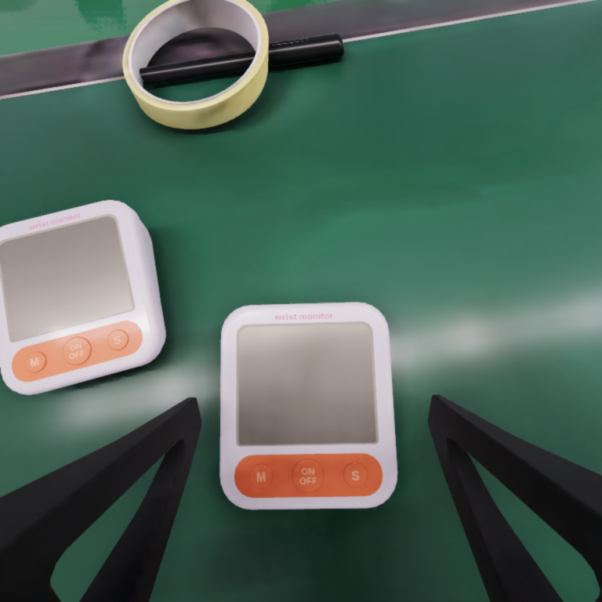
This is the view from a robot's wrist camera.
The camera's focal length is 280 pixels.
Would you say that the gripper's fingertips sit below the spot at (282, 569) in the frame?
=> No.
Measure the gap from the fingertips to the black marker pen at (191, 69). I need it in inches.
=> I estimate 8.7 in.
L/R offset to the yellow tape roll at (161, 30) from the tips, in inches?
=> Close to 3.9 in to the left.
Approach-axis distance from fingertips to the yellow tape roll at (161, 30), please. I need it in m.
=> Roughly 0.151 m ahead of the tips.
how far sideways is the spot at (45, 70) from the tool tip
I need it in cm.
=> Close to 18.8 cm to the left.
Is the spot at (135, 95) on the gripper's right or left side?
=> Confirmed: left.
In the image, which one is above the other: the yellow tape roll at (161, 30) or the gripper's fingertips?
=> In the image, the yellow tape roll at (161, 30) is above the gripper's fingertips.
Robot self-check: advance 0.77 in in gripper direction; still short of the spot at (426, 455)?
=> no
